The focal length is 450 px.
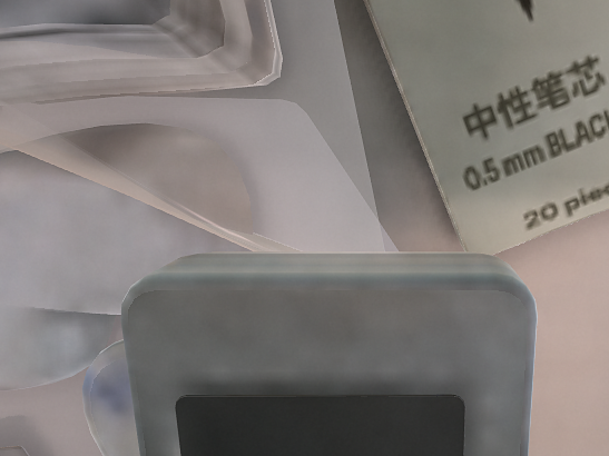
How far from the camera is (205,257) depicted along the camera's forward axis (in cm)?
6.0

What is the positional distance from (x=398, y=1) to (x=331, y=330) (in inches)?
4.64

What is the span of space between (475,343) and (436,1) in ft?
0.389

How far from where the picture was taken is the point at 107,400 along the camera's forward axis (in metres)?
0.167

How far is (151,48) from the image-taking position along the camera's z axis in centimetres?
13.1

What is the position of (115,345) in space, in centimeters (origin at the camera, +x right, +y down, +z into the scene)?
(-5.9, 3.9, 16.7)

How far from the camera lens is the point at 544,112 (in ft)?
0.424

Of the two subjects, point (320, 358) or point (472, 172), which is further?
point (472, 172)

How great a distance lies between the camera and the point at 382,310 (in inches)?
1.90

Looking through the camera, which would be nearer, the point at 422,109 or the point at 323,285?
the point at 323,285

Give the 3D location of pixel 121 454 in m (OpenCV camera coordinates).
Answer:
(-0.059, 0.077, 0.171)

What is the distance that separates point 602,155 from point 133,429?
18.0 cm

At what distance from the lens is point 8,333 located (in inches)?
7.43

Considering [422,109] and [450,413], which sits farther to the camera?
[422,109]

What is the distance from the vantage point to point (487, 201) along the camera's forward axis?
13.8cm

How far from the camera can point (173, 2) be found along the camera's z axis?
0.118 m

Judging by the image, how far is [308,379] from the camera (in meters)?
0.052

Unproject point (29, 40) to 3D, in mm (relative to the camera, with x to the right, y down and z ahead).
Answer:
(-66, -47, 134)

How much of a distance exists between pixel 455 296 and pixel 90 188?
0.502ft

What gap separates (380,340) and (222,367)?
0.71 inches
